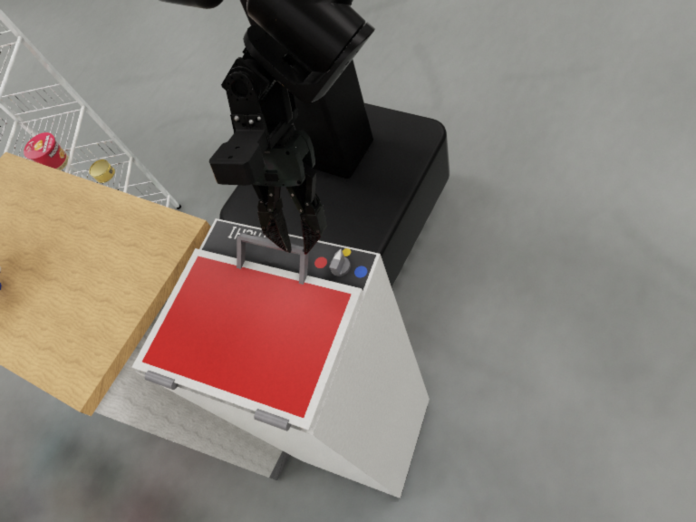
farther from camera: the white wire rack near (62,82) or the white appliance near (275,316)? the white wire rack
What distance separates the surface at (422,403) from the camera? about 1.47 meters
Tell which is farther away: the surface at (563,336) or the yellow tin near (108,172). the yellow tin near (108,172)
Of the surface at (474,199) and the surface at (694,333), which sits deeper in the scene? the surface at (474,199)
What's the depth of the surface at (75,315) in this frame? about 0.89 meters
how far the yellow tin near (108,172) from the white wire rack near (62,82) about 0.35 meters
